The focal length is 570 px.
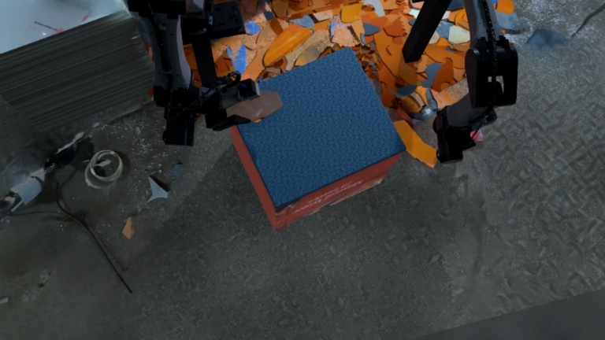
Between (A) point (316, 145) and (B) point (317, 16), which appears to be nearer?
(A) point (316, 145)

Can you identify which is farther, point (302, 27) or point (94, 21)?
point (302, 27)

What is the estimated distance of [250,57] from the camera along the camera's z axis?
1.727 m

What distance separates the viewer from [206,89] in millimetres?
1184

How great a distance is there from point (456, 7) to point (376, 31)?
0.289 meters

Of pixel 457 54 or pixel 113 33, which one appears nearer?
pixel 113 33

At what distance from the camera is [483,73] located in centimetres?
117.9

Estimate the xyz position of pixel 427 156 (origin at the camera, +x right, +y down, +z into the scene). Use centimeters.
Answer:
(37.3, -4.1, 168.6)

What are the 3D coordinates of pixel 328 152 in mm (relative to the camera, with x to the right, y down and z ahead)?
(60, -42, 1335)

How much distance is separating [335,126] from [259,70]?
0.462 meters

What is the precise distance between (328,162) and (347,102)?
16.1cm

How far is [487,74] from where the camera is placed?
1172mm

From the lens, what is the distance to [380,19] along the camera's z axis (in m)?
1.767

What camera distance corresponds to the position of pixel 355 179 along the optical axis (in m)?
1.425

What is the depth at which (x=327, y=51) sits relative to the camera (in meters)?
1.738

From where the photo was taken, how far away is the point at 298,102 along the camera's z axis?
4.484 feet

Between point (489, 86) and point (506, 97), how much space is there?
0.165 ft
